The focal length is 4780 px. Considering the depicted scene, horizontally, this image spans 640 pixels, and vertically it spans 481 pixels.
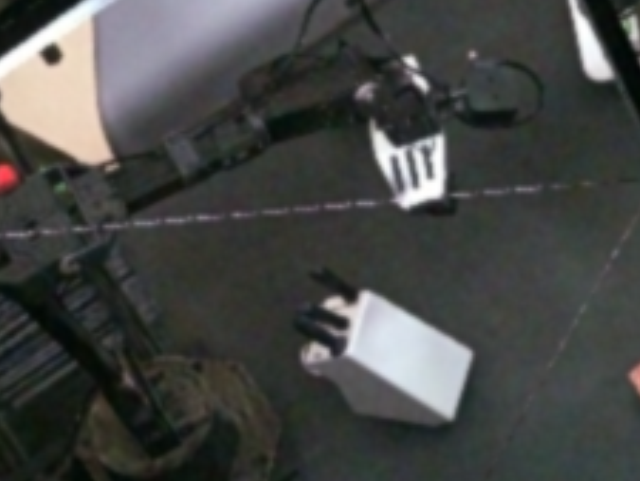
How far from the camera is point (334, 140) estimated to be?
4.709 meters

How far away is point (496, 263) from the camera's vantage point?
15.052ft

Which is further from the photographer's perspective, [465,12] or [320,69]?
[465,12]

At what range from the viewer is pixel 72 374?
467.2 cm

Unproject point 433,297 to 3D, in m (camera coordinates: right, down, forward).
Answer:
(0.109, 0.055, 4.591)

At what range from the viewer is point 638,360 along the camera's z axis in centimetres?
449.2

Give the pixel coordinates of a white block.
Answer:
(391, 368)

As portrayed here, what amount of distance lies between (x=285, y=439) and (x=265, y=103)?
1.531 feet

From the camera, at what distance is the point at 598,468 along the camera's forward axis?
445.1 cm

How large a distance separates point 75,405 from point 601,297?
0.529 metres

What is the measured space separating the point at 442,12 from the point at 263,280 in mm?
329

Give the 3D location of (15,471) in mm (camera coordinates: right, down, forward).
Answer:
(-294, 222, 4609)

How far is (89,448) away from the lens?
4.591m

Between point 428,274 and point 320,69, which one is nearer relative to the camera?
point 320,69

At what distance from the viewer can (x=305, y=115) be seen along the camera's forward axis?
422.3 centimetres

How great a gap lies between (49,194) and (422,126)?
0.348 metres

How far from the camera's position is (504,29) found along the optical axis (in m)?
4.712
